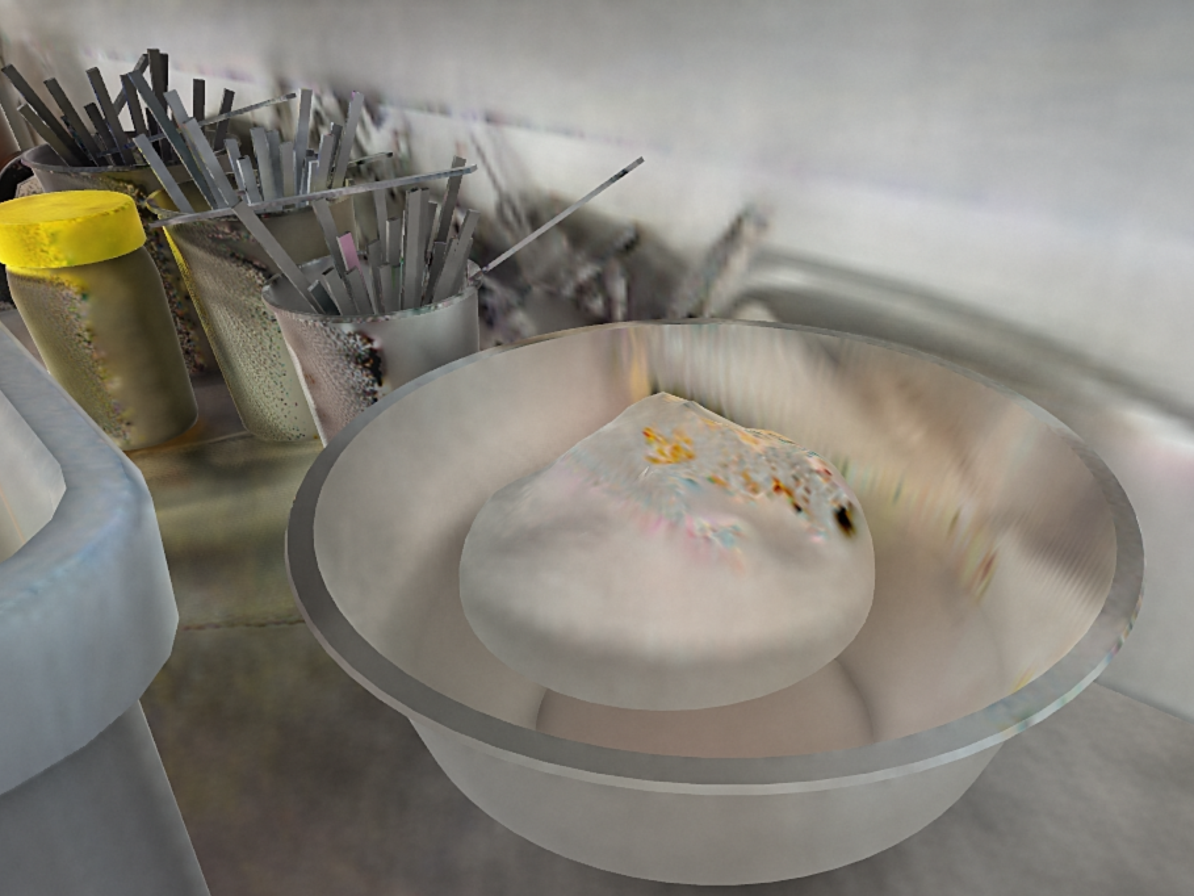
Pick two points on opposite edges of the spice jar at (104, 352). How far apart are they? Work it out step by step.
Physical size ≈ 9.5 cm
Edge pixels: (80, 265), (132, 449)
Size in pixels = √((132 - 80)² + (449 - 265)²) = 191 px
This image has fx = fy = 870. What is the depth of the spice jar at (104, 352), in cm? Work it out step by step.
Depth = focal length × physical size / size in pixels = 870 × 9.5 / 191 = 43.3 cm
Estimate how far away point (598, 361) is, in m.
0.33
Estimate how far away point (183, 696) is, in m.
0.32
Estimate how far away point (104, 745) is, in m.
0.11
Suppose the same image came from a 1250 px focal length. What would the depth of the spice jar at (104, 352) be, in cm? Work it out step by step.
Depth = focal length × physical size / size in pixels = 1250 × 9.5 / 191 = 62.2 cm
